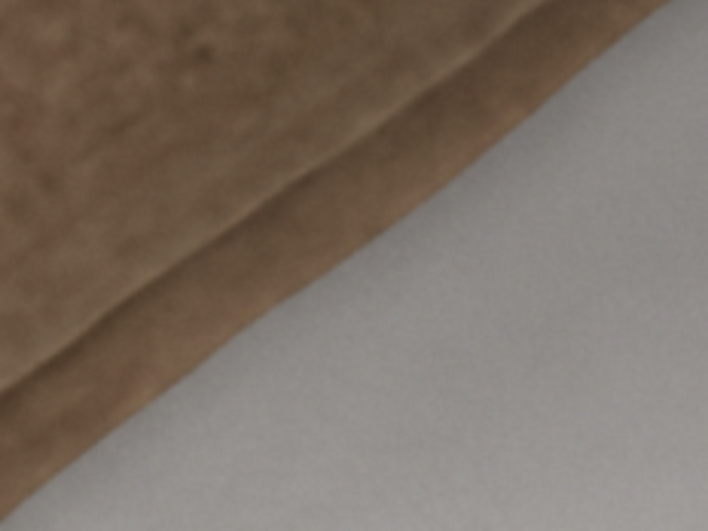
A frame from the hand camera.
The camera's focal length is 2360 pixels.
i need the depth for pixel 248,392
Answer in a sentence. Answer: The depth is 0.274 m.
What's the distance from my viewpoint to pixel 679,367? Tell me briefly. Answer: Looks like 0.284 m.
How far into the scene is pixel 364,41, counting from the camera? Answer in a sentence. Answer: I'd estimate 0.251 m.
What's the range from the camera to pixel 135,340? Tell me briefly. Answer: Estimated at 0.264 m.
